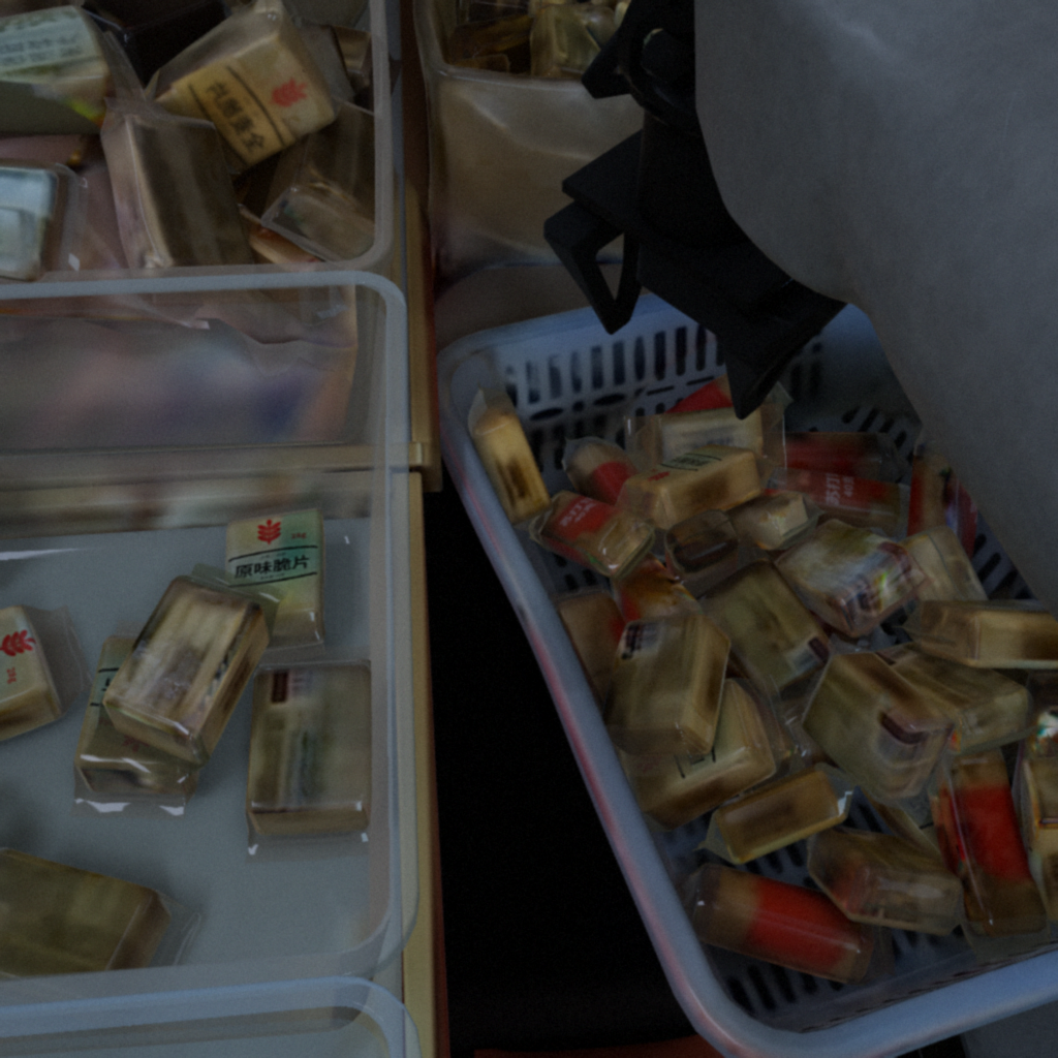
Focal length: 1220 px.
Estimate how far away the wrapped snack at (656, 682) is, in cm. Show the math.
Actual span ≈ 5.7 cm
Edge pixels: (610, 674), (722, 694)
Span in pixels = √((722 − 610)² + (694 − 674)²) = 114 px
Depth = focal length × actual span ÷ span in pixels = 1220 × 5.7 ÷ 114 = 61.0 cm
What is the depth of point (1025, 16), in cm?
26.3
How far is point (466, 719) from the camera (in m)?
0.70
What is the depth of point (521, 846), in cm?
65.0
